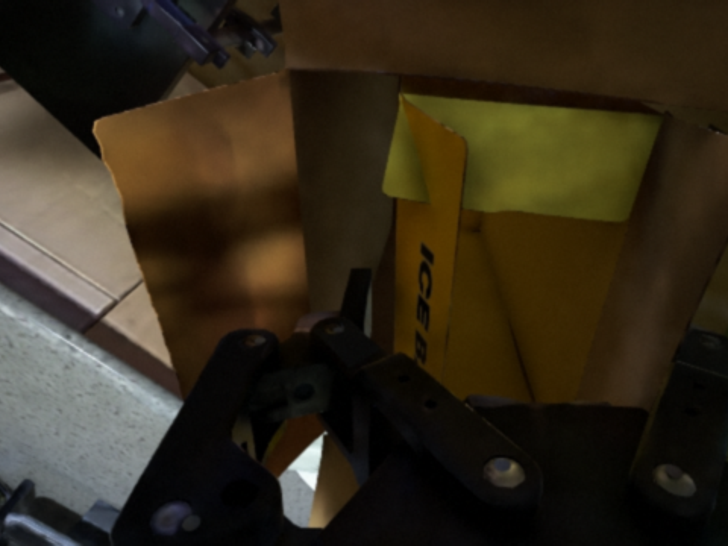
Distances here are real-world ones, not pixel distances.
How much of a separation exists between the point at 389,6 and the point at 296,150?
47mm

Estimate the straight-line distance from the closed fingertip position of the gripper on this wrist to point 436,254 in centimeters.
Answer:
5.9

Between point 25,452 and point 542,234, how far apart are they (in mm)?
805

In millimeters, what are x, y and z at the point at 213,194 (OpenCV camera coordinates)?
(-38, -20, 124)

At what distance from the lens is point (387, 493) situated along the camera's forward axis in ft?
0.258

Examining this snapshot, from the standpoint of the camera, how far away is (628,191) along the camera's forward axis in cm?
11.9

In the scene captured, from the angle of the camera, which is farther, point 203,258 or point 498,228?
point 498,228

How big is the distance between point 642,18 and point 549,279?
114 millimetres

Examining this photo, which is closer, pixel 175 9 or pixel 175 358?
pixel 175 358

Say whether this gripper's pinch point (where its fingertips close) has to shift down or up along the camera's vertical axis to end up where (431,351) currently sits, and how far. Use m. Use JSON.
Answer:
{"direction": "down", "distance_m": 0.018}

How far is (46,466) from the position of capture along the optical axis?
72.2cm

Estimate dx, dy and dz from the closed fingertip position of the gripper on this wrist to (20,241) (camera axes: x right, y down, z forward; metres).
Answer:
(-0.477, -0.043, 0.459)

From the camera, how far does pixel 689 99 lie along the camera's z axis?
112mm

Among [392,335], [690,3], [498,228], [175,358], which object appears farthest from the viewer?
[498,228]

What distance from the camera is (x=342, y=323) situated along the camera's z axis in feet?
0.398

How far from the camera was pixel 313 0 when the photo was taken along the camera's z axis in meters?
0.118

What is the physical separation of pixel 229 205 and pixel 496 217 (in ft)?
0.715

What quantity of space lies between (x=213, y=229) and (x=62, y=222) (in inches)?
26.59

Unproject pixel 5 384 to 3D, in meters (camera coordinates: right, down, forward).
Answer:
(-0.453, 0.141, 0.630)

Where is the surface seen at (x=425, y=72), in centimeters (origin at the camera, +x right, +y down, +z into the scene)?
(1.6, -5.1, 12.3)

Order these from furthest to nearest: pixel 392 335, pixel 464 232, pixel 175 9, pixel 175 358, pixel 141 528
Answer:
pixel 175 9, pixel 464 232, pixel 392 335, pixel 175 358, pixel 141 528

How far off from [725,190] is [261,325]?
124 mm

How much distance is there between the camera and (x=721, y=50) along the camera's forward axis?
105 millimetres

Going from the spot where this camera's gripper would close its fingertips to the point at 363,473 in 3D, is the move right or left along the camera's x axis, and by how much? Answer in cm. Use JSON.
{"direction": "left", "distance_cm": 4.2}

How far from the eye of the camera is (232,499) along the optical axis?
0.259 ft

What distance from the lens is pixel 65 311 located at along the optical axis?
607 mm

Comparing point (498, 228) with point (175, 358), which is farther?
point (498, 228)
